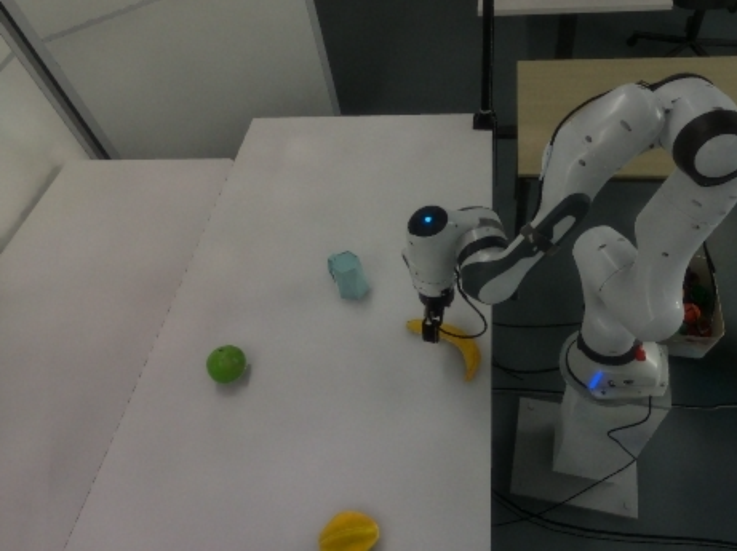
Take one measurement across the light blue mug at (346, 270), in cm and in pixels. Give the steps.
Real span ~ 12.1 cm
Edges: (339, 254), (358, 298)
Span in pixels = sqrt((358 - 339)**2 + (298 - 254)**2) = 48 px
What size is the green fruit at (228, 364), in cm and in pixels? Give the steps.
Real span ~ 8.1 cm
Edges: (206, 364), (245, 364)
Span in pixels = 245 - 206 = 39 px
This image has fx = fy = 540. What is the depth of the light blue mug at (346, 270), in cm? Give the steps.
Depth = focal length * real span / span in pixels = 540 * 12.1 / 48 = 136.1 cm
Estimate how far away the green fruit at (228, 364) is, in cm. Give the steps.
Depth = focal length * real span / span in pixels = 540 * 8.1 / 39 = 112.2 cm
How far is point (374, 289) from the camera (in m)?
1.33
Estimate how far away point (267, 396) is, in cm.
118.2
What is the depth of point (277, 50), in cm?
217.9
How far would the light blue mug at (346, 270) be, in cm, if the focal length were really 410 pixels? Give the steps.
Depth = focal length * real span / span in pixels = 410 * 12.1 / 48 = 103.4 cm
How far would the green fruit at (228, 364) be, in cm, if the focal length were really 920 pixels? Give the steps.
Depth = focal length * real span / span in pixels = 920 * 8.1 / 39 = 191.1 cm
